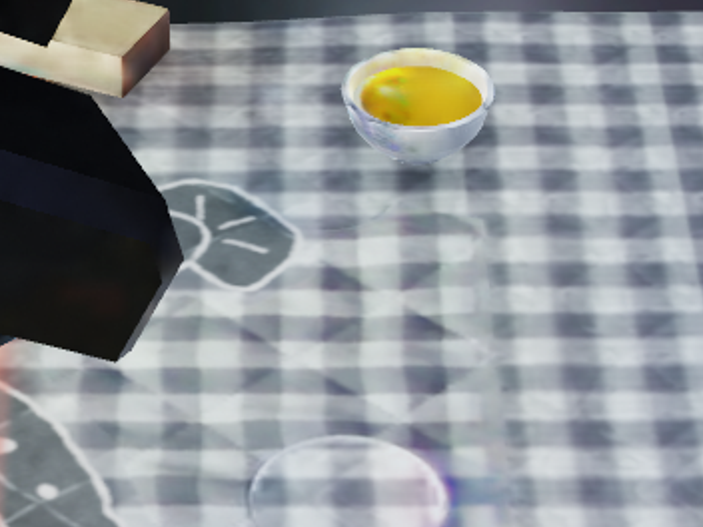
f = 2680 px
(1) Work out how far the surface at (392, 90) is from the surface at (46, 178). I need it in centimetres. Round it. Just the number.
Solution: 33
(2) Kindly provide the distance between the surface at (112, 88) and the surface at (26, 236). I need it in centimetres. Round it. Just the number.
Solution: 35
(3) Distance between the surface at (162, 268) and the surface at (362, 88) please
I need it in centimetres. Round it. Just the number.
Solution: 32
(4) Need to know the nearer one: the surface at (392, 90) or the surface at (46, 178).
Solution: surface at (46, 178)
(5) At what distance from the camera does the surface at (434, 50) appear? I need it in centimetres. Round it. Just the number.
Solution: 75
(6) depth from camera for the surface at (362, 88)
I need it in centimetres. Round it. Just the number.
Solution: 74
